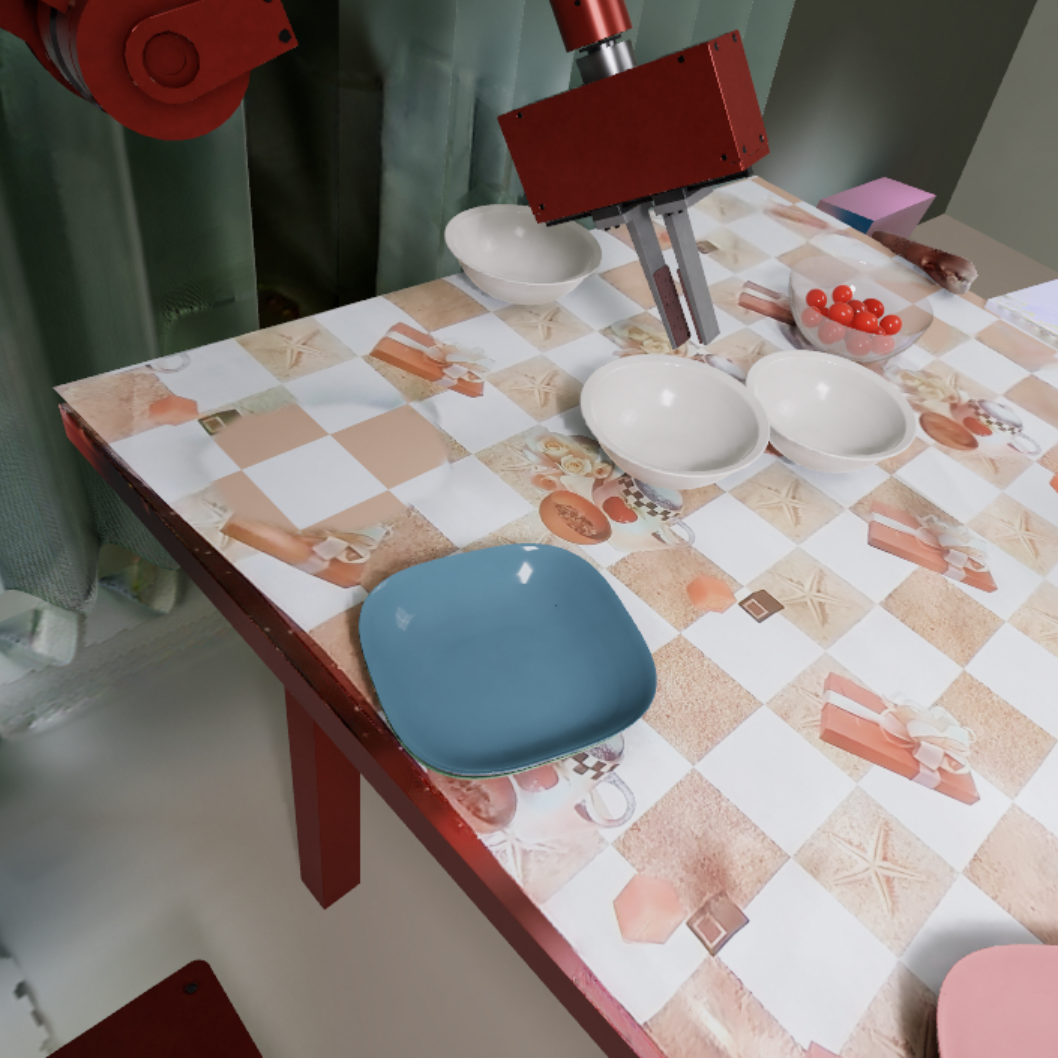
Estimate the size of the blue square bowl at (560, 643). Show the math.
True size ≈ 14.6 cm
Edges: (378, 697), (629, 613)
Apparent size = √((629 - 378)² + (697 - 613)²) = 265 px
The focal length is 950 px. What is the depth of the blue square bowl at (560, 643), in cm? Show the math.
Depth = focal length × true size / apparent size = 950 × 14.6 / 265 = 52.3 cm
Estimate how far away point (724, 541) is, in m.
0.656
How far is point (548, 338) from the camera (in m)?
0.800
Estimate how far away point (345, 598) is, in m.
0.558
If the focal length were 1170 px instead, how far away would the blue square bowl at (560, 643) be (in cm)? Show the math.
Depth = focal length × true size / apparent size = 1170 × 14.6 / 265 = 64.5 cm
